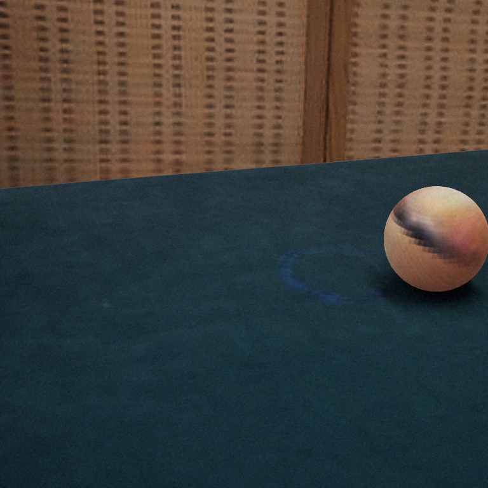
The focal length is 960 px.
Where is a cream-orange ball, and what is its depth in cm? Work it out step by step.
Position in the image: (429, 218)
Opposite edges: (399, 201), (473, 276)
Apparent span = sqrt((473 - 399)^2 + (276 - 201)^2) = 105 px
Real span ≈ 6.3 cm
Distance = focal length * real span / apparent span = 960 * 6.3 / 105 = 57.6 cm
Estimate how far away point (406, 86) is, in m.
1.126
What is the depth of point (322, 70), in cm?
106.8
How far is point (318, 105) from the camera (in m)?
1.082
